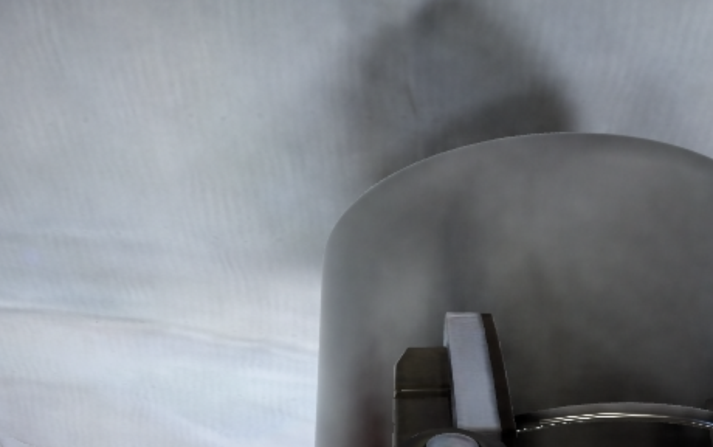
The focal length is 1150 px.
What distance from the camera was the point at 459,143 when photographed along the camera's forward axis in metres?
0.262

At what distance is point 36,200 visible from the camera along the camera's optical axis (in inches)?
11.22

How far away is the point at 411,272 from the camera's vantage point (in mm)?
192

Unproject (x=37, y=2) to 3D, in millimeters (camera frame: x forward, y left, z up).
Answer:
(243, 67, 47)

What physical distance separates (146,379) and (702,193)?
18.7 cm

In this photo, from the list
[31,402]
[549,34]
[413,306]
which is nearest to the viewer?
[413,306]

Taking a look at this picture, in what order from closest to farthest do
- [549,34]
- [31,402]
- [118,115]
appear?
[549,34]
[118,115]
[31,402]

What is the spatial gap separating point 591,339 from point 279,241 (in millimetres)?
127

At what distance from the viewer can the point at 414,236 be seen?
0.195 m

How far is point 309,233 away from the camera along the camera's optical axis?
0.287 metres

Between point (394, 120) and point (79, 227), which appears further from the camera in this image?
point (79, 227)

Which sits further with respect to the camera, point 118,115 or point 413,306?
point 118,115

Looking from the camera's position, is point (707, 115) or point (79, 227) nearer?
point (707, 115)

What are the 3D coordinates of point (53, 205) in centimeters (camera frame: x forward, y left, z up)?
(28.5, 7.5, 0.4)

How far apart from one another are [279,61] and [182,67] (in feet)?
0.072

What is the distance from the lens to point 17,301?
12.21 inches

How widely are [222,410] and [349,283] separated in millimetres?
142

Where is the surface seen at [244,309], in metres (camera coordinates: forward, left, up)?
(0.307, 0.030, -0.023)

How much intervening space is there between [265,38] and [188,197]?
0.172ft

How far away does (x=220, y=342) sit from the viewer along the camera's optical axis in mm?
315

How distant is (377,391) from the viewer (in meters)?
0.187

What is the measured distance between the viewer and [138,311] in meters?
0.309
